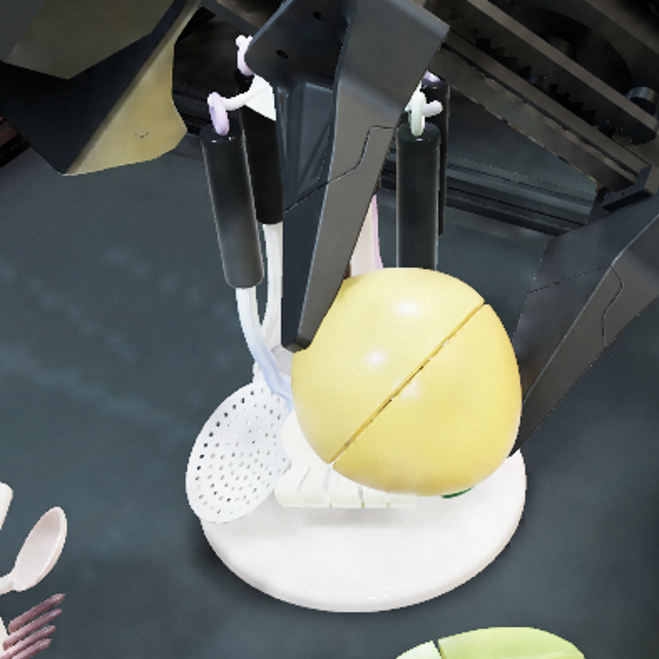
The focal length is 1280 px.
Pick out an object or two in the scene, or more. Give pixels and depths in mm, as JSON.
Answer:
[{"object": "toy yellow fruit", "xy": [447, 400], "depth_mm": 267}, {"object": "toy spoon", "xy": [32, 551], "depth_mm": 434}, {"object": "toy skimmer", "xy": [233, 151], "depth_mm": 418}, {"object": "hanging utensil", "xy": [408, 213], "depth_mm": 423}]

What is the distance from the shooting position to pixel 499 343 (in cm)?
27.7

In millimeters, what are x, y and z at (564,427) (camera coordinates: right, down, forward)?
(105, 44, 567)

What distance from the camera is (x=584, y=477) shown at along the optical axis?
541 millimetres

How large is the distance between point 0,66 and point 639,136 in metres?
0.196

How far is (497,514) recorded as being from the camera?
1.691ft

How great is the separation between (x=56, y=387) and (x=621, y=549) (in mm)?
272

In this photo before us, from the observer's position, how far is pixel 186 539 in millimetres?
530

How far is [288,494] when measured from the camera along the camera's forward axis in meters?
0.481

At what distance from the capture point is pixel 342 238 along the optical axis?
28.0 cm

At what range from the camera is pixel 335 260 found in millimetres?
279

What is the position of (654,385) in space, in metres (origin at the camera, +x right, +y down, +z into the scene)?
(0.150, 0.026, 0.585)

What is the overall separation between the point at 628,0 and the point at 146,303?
40.1 cm

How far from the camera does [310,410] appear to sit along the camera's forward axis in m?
0.277

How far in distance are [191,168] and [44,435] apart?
22.5 centimetres
